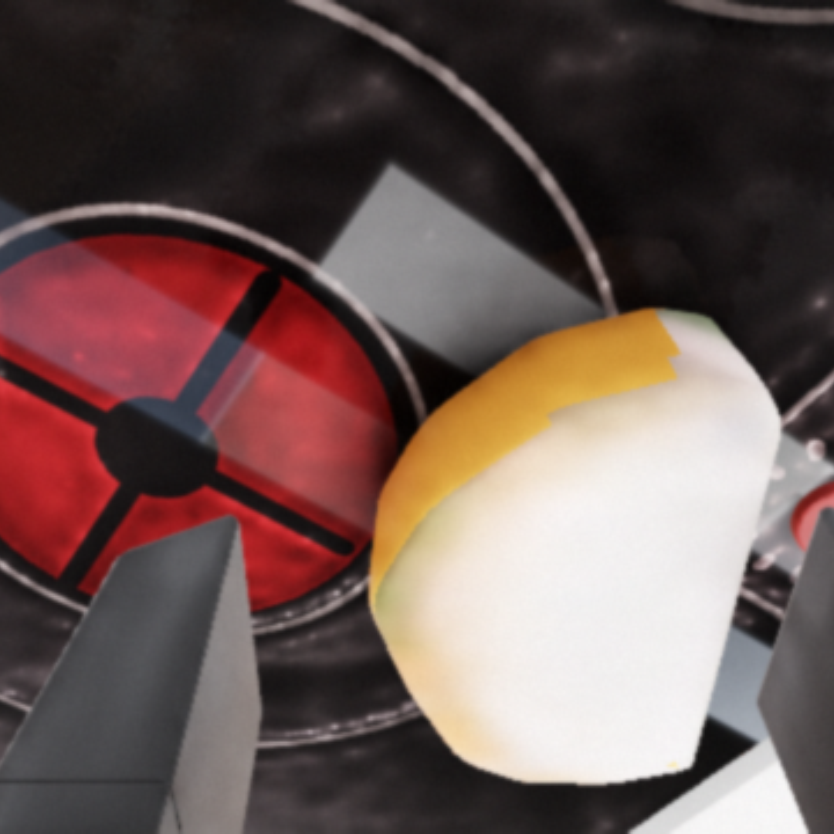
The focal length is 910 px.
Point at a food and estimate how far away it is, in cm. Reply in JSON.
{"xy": [575, 596], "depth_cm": 9.5}
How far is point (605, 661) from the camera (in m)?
0.100
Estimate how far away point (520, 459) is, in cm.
8.6
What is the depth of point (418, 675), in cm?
10.2
